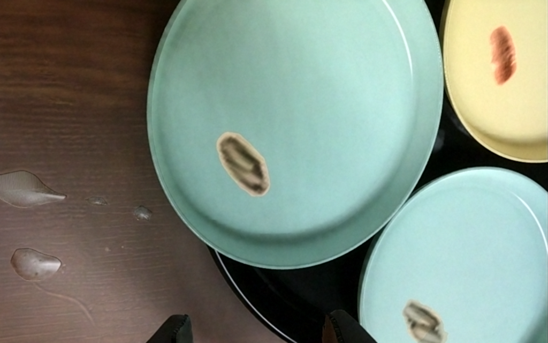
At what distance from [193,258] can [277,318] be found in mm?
67

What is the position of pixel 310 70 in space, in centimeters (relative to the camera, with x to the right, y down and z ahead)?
(2.1, -5.8, 24.5)

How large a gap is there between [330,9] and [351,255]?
0.166 m

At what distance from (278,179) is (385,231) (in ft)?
0.270

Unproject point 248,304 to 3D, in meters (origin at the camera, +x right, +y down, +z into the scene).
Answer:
(-0.016, 0.083, 0.265)

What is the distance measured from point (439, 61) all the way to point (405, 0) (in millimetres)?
43

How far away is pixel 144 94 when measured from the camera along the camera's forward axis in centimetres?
24.0

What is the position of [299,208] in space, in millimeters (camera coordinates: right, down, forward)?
(16, 24, 268)

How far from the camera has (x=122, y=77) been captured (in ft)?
0.769

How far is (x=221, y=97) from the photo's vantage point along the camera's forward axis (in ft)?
0.743

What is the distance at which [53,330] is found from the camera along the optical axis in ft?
0.847

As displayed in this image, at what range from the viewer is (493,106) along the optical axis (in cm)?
30.2

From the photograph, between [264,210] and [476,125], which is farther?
[476,125]

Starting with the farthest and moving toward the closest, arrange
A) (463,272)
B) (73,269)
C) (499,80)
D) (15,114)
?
(463,272) > (499,80) > (73,269) > (15,114)

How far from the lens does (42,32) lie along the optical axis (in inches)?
8.58

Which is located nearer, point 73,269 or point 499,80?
point 73,269

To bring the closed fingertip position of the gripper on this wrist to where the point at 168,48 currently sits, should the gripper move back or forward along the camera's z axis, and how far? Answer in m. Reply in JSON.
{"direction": "forward", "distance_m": 0.109}

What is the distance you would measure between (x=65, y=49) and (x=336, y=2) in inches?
5.91

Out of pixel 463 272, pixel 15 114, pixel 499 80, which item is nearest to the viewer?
pixel 15 114

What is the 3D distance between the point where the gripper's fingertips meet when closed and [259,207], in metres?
0.161

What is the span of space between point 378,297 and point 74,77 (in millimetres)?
242

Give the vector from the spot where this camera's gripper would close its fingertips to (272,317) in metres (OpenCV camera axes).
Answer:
(0.002, 0.057, 0.179)

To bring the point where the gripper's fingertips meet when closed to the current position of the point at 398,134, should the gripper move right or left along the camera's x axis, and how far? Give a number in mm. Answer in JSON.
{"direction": "right", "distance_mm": 88}

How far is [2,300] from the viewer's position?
0.245 metres

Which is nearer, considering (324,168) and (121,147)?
(121,147)

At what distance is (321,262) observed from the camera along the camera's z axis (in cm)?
26.3

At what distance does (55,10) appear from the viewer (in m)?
0.217
